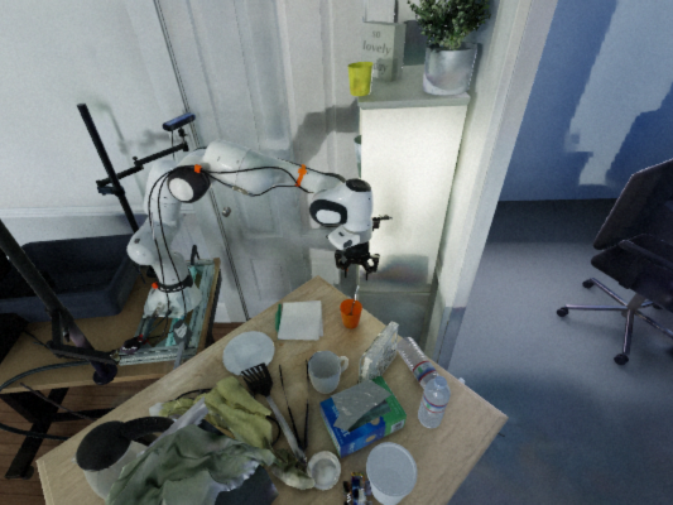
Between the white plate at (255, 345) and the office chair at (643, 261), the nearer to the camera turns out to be the white plate.
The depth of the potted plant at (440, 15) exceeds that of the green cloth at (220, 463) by 0.2 meters.
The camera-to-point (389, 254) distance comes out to 1.4 meters.
